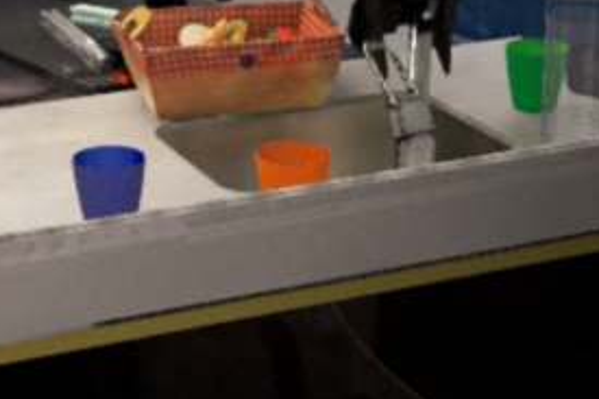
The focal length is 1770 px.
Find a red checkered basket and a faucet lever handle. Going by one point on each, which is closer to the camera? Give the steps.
Red checkered basket: pixel (229, 79), depth ≈ 217.5 cm
Faucet lever handle: pixel (414, 121), depth ≈ 190.3 cm
Compare the depths: 190.3 < 217.5
Closer to the camera: faucet lever handle
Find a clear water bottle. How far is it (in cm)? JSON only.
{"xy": [563, 114], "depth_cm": 195.6}
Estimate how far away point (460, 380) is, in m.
2.29
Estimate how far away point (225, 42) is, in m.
2.16
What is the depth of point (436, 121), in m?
2.26
